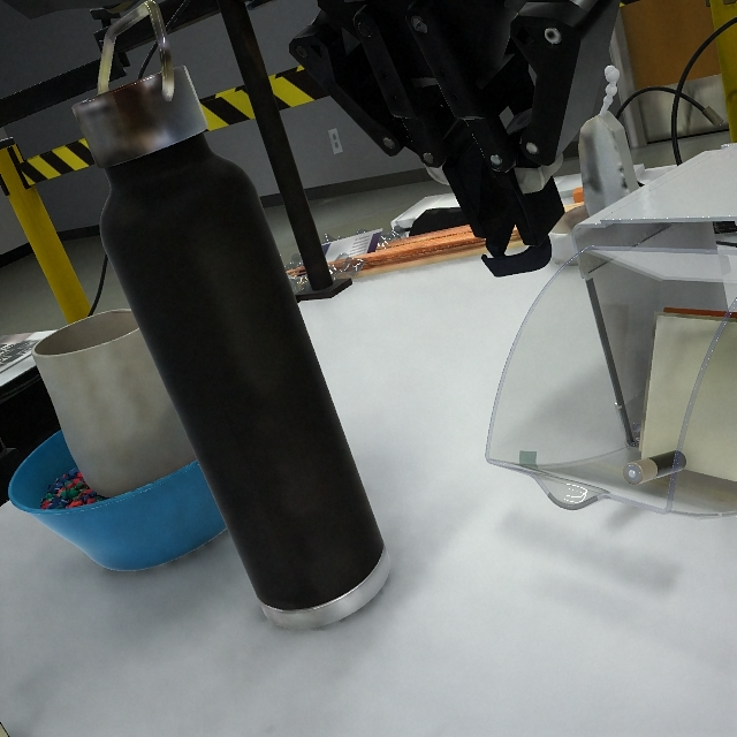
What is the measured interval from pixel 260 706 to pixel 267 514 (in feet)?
0.29

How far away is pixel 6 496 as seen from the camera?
950 millimetres

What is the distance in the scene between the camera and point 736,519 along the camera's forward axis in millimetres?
416

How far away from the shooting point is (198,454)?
1.366 feet

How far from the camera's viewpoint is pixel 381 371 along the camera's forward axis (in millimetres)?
720

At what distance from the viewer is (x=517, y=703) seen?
0.36m

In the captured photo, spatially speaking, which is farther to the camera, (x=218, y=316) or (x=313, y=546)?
(x=313, y=546)

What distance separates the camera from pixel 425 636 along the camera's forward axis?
41.0 centimetres

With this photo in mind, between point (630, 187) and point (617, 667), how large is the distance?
532mm

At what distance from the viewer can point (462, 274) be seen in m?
0.89

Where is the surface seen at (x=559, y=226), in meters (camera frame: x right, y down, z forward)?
(0.186, -0.139, 0.854)

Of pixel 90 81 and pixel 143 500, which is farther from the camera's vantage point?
pixel 90 81

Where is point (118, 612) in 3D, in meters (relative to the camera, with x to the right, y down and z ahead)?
(-0.147, 0.143, 0.512)

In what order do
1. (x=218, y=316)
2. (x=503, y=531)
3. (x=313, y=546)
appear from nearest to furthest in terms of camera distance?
(x=218, y=316)
(x=313, y=546)
(x=503, y=531)

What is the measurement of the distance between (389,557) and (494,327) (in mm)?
303

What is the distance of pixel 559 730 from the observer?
33.7 centimetres

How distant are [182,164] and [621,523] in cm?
27.3
